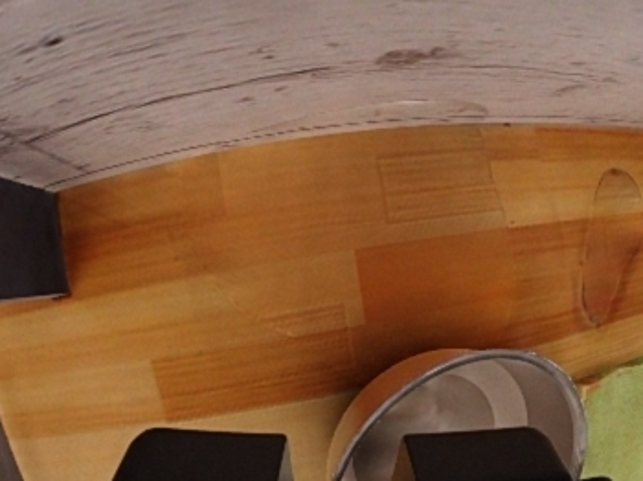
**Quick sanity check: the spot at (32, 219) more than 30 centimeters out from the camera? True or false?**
false

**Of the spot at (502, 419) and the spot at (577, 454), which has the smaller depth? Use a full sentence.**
Of the two, the spot at (502, 419) and the spot at (577, 454), the one nearest the camera is the spot at (577, 454).

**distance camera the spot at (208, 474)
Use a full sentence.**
The distance from the camera to the spot at (208, 474) comes out to 3.9 centimeters.

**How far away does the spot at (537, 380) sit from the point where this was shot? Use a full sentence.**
The range from the camera to the spot at (537, 380) is 15.4 centimeters.

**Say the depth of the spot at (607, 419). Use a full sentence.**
The estimated depth of the spot at (607, 419) from the camera is 18.0 centimeters.

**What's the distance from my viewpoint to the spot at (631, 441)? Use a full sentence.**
In camera coordinates, the spot at (631, 441) has a depth of 18.5 centimeters.

